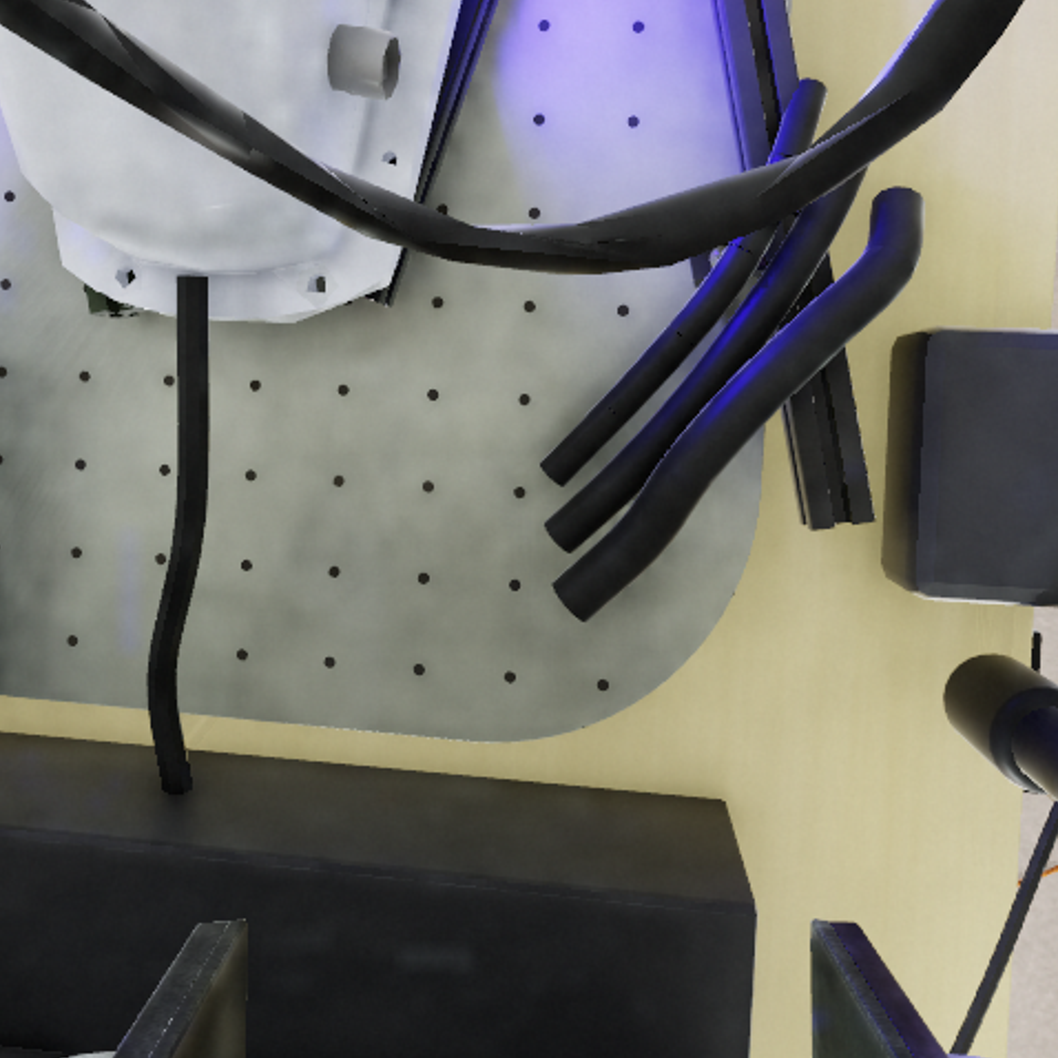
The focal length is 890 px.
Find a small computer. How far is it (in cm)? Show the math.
Position in the image: (970, 401)
Endpoints: (991, 604), (1004, 327)
Apparent span = sqrt((1004 - 991)^2 + (604 - 327)^2) = 277 px
True span: about 10.3 cm
Depth = focal length * true span / apparent span = 890 * 10.3 / 277 = 33.1 cm
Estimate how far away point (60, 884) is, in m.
0.324
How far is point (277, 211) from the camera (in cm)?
30.4
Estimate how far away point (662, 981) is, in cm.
30.3
